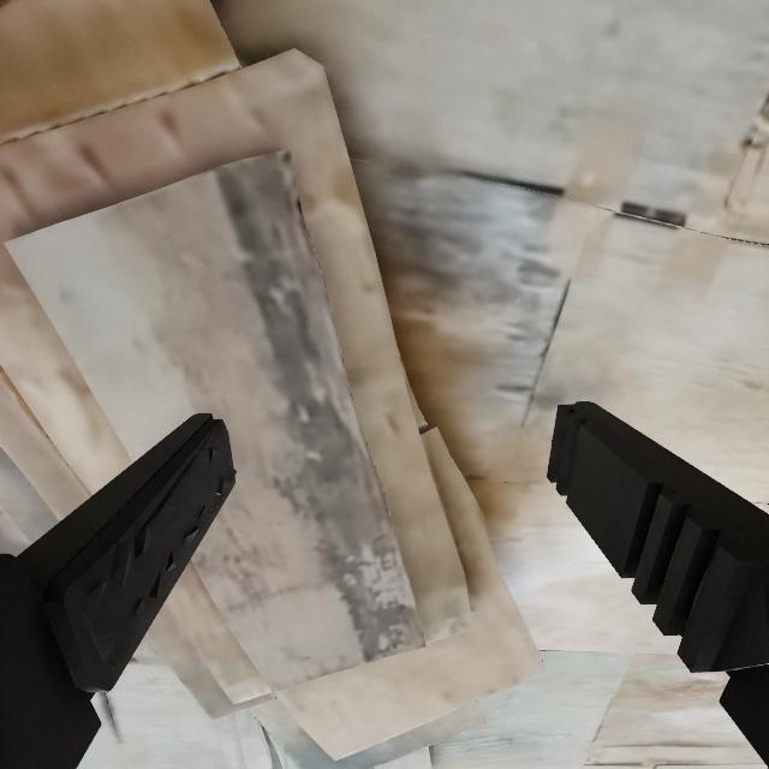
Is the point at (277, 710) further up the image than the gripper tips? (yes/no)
no
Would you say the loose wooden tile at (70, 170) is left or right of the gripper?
left
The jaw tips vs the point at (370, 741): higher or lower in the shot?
higher
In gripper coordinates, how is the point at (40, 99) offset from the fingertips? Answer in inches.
left 3.0 in; up 2.6 in; forward 1.4 in
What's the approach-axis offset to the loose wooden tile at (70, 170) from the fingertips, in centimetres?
3.2 cm
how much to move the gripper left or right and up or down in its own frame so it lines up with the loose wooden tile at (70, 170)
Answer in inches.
left 2.8 in; up 2.1 in
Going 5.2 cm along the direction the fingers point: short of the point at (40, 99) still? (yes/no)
no
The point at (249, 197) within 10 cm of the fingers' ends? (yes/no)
yes
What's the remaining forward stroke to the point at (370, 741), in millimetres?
29 mm
